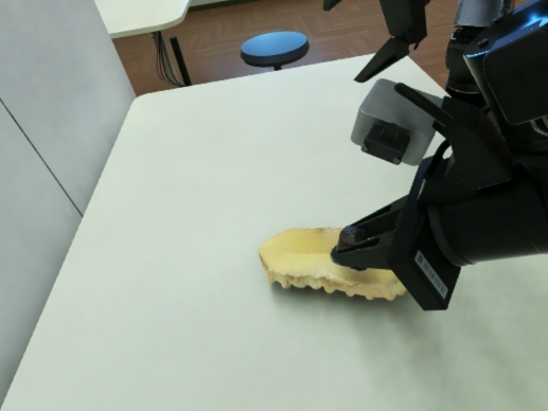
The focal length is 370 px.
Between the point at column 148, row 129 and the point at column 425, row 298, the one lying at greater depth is the point at column 148, row 129.
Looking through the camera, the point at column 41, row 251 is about 434 mm away.
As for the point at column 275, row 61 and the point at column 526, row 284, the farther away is the point at column 275, row 61.
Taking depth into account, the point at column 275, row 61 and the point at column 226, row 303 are 1359 mm apart.
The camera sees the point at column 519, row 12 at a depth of 163 mm.
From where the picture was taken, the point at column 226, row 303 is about 383 mm away.
